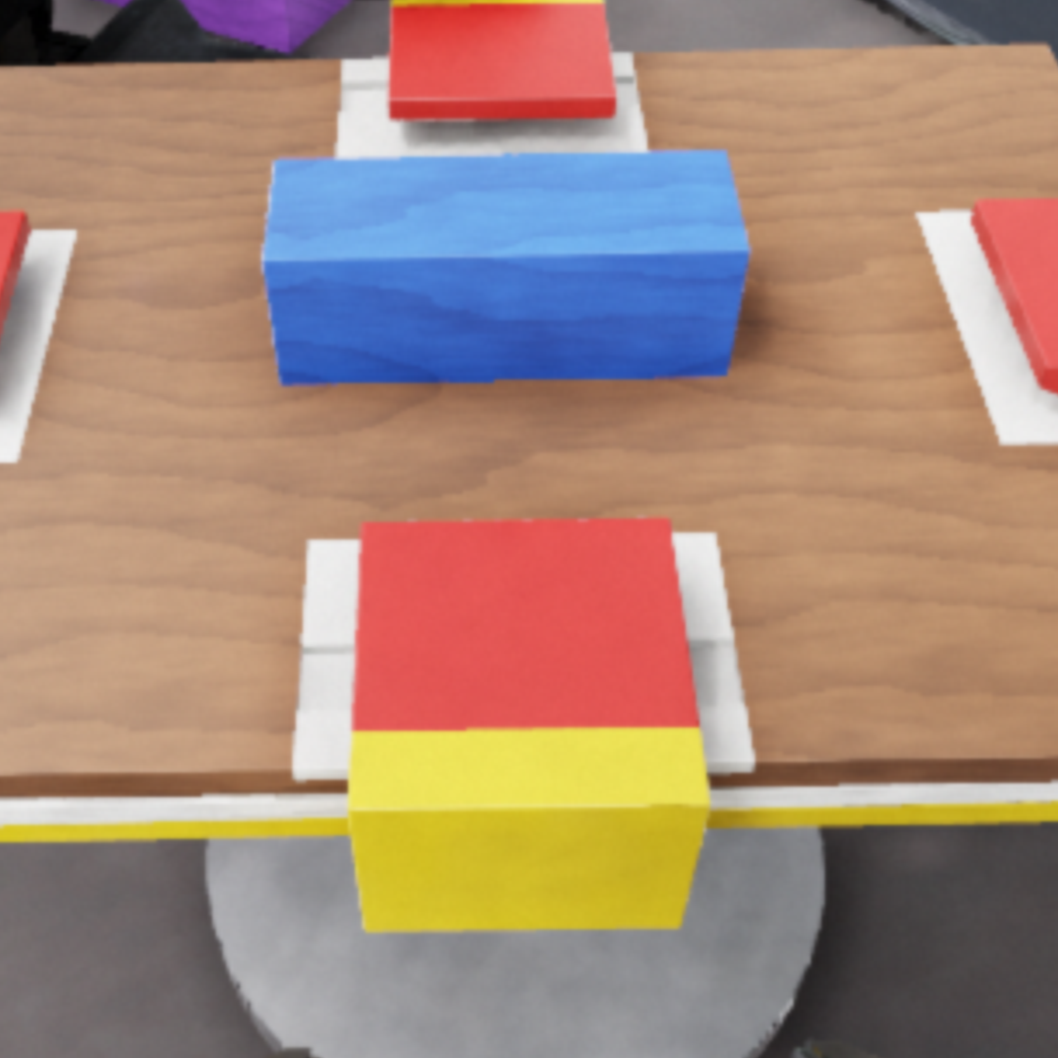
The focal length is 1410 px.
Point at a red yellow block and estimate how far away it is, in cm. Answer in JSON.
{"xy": [551, 774], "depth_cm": 10.2}
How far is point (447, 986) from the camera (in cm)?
20.6
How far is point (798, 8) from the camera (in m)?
0.40
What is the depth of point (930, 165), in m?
0.16
